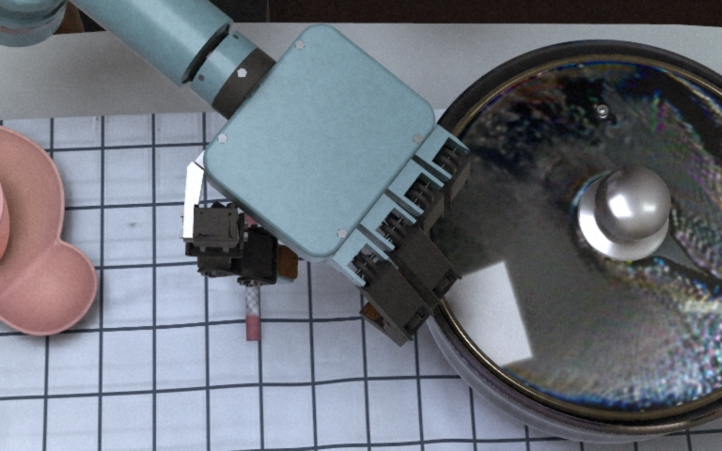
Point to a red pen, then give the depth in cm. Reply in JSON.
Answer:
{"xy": [254, 291], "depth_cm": 99.7}

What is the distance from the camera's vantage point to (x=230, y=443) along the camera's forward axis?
3.167ft

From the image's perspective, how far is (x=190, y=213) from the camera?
745mm

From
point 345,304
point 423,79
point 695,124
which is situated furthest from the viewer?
point 423,79

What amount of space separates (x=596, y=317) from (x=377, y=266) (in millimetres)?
178

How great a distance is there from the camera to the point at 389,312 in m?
0.779

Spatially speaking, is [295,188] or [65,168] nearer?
[295,188]

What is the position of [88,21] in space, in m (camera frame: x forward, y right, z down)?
(1.585, -0.306, -0.230)

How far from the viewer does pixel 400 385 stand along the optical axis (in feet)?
3.228

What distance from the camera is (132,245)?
3.335 ft

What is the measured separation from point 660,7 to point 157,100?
104.6 centimetres

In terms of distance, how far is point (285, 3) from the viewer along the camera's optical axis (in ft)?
6.240

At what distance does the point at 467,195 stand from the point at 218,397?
0.752 ft

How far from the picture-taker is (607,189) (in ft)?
2.808

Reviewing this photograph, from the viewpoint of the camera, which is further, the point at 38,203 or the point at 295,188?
the point at 38,203

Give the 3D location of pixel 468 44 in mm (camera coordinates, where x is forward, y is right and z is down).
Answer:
(1087, 83, -139)

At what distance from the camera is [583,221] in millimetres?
887

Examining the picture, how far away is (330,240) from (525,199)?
0.186m
